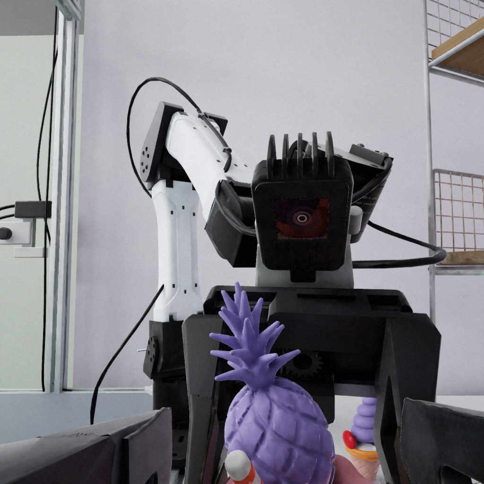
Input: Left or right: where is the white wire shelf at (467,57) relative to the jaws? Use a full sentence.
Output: Relative to the gripper, the white wire shelf at (467,57) is on the right.
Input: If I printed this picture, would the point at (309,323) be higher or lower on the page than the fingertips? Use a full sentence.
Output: The point at (309,323) is higher in the picture.
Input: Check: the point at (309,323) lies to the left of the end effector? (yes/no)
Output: No
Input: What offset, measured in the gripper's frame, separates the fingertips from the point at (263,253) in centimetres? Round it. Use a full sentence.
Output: For the tool tip to get to the point at (263,253), move it 0 centimeters left, 4 centimeters up and 6 centimeters forward.
